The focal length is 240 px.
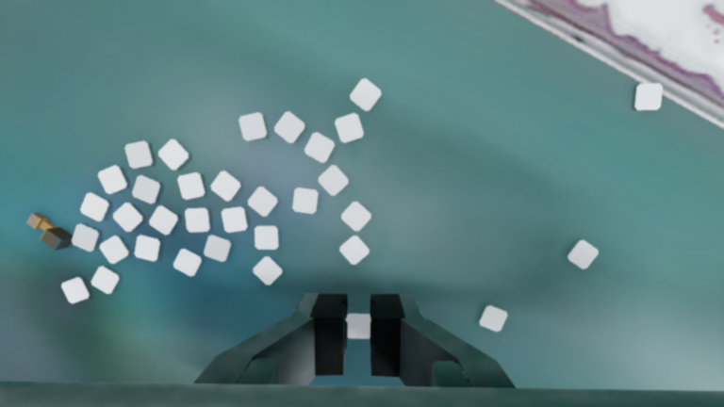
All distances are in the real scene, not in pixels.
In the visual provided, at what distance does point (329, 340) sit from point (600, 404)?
0.056 m

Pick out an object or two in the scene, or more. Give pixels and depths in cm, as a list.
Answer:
- small white square [649, 100]: 8.9 cm

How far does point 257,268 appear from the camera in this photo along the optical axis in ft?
0.319

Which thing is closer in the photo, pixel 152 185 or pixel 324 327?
pixel 324 327

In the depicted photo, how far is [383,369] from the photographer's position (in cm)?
6.9

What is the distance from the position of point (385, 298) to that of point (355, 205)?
3.5 cm

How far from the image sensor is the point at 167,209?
0.096m

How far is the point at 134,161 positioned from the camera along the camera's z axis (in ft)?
0.308

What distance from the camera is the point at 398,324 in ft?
0.221

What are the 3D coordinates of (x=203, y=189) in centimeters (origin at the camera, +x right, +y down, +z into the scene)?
(-6.2, -0.5, 9.5)

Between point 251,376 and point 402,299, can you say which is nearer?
point 251,376

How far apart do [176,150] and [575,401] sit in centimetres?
12.6

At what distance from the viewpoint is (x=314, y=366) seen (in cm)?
6.9

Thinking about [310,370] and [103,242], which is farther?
[103,242]

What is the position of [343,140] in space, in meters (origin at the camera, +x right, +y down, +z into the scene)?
(-0.007, -0.024, 0.092)

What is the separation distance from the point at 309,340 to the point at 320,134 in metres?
0.069

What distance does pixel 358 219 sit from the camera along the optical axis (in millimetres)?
95

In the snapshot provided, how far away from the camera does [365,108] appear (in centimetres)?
9.1
